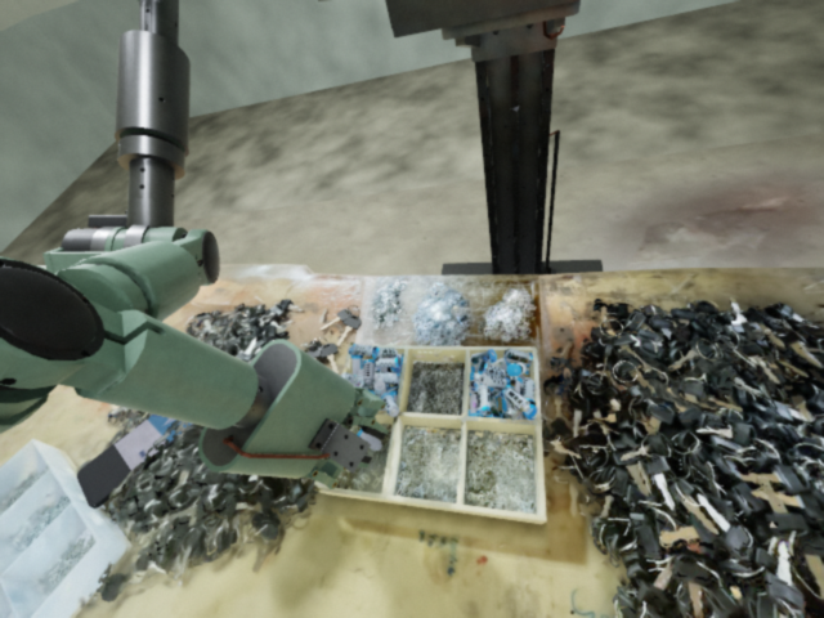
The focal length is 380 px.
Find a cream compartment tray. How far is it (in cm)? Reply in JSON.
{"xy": [533, 425], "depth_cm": 40.5}
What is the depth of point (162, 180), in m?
0.436
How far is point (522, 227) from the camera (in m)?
1.027
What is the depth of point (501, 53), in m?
0.649
